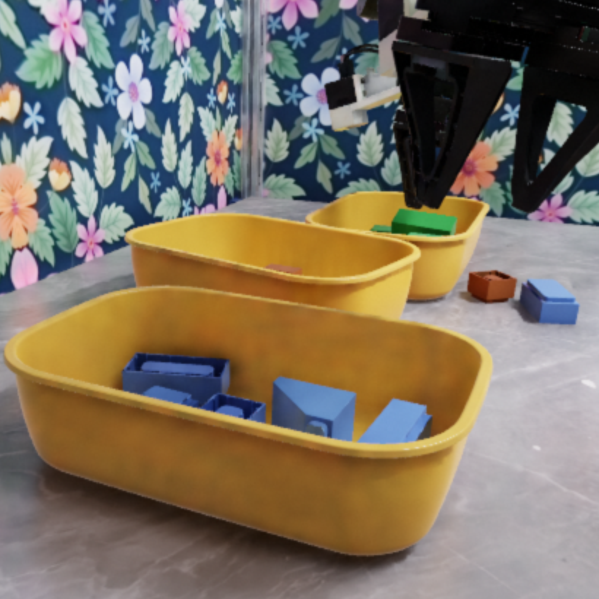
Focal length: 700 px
The distance of the blue toy brick @ [550, 306] from the brown toy brick @ [498, 282] is about 2.5 inches.
The Euclidean distance from point [583, 257] to point [376, 205] measures 10.1 inches.
The blue toy brick @ [550, 306] sits 25.0 inches from the camera.
